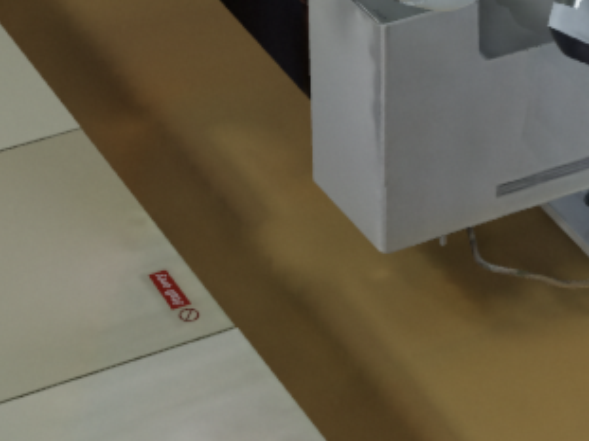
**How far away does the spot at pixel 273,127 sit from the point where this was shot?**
3.75 metres

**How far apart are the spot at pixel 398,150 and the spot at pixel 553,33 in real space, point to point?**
0.40 metres

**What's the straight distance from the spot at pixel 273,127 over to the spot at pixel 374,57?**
0.64 metres

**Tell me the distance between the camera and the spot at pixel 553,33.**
2.85 metres

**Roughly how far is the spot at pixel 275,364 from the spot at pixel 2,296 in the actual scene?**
0.49 metres

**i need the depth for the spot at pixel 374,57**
3.12 metres

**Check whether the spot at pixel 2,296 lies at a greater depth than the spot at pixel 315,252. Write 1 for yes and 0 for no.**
0

